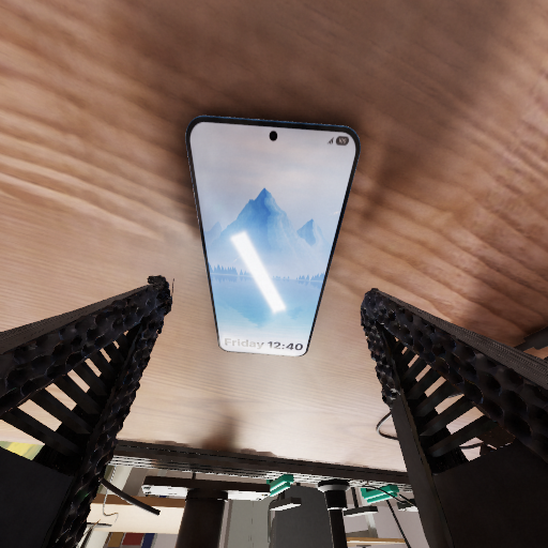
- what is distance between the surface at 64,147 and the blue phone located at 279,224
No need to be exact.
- 4 in
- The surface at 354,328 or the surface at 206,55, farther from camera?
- the surface at 354,328
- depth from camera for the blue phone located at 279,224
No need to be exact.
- 4 in
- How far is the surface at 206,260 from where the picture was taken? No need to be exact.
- 5 in
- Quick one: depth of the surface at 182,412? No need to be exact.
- 10 in
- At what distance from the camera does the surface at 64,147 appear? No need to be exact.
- 4 in
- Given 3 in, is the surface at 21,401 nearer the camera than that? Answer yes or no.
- yes
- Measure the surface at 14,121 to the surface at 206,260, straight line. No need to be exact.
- 4 in
